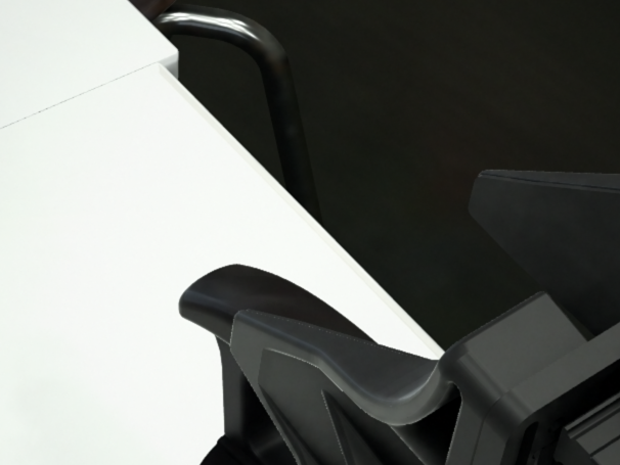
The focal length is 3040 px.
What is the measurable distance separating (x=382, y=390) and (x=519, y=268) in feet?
5.166

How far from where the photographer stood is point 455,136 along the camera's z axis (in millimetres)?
2165

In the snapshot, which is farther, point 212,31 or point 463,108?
point 463,108

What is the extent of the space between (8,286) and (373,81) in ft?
3.961

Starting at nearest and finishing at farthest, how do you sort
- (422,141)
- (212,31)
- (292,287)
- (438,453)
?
(438,453) < (292,287) < (212,31) < (422,141)

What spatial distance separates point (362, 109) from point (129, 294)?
117.9 centimetres

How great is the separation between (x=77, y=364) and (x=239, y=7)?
50.83 inches

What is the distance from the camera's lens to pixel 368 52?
7.314 feet

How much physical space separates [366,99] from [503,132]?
103mm

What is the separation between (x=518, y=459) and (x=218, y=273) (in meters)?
0.177

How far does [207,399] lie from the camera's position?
979 millimetres

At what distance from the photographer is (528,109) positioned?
86.12 inches

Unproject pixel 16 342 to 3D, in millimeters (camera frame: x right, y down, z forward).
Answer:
(-96, 36, 996)

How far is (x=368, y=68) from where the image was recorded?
221.6cm

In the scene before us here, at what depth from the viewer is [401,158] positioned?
84.49 inches

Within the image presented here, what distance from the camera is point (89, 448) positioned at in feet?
3.160

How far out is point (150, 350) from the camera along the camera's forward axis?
0.995 m

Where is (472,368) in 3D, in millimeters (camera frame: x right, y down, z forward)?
(24, 20, 453)

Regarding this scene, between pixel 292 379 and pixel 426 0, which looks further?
pixel 426 0

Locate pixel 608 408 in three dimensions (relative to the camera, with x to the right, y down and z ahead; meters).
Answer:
(0.045, 0.027, 0.459)

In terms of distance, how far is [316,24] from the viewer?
225.1 centimetres

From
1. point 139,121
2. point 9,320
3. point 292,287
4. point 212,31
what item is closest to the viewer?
point 292,287
